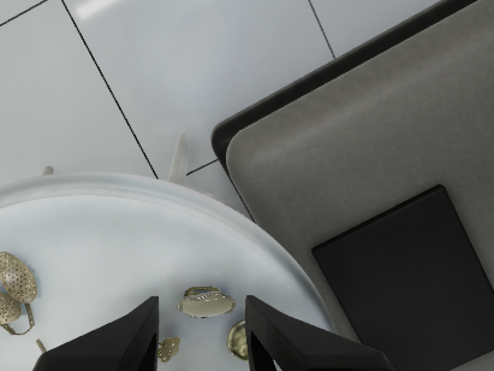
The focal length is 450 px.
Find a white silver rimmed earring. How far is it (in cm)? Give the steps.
Location: (212, 305)
Edges: (176, 304), (235, 300)
Size in pixels = sqrt((235 - 176)^2 + (304 - 300)^2) = 59 px
Real size ≈ 2.3 cm
Depth = focal length * real size / size in pixels = 450 * 2.3 / 59 = 17.5 cm
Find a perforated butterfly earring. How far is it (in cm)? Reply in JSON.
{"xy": [19, 278], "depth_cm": 18.0}
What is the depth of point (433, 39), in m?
0.452
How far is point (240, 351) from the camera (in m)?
0.184
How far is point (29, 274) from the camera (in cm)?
18.2
